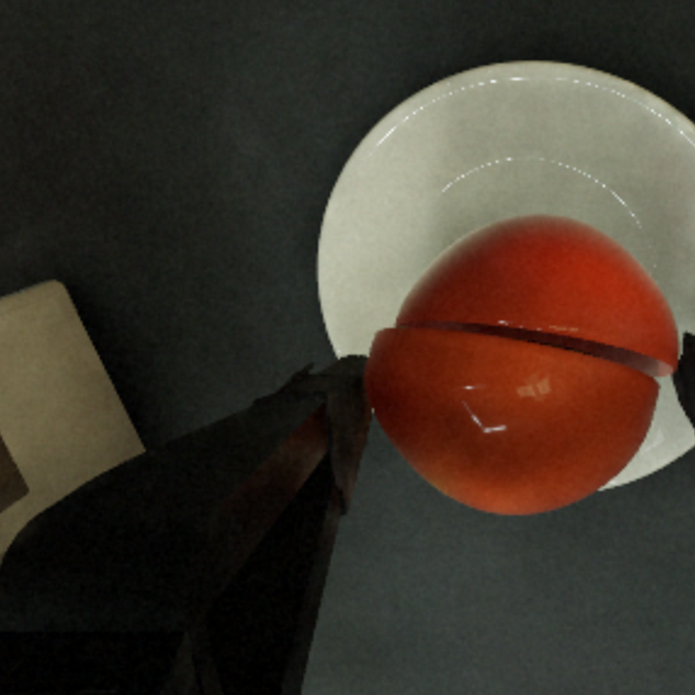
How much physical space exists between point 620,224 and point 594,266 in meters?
0.04

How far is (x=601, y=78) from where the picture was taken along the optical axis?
0.425 ft

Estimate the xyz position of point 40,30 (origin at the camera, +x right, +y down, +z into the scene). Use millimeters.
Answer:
(-80, -85, 189)

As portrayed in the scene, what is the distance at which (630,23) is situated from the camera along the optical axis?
13.4cm

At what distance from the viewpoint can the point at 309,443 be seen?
0.11 metres

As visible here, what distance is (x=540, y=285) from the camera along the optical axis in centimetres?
11.2

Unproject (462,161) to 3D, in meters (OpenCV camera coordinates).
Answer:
(0.027, -0.043, 0.154)

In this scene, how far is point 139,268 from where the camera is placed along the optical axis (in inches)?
8.07

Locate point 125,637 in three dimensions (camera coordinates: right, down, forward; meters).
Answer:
(-0.020, 0.027, 0.077)

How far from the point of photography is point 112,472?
3.70 inches

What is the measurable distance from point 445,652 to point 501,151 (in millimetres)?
142

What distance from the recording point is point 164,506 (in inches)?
3.25

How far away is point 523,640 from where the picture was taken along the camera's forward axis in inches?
7.91

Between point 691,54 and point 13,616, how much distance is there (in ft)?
0.47

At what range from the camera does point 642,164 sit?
0.448 ft
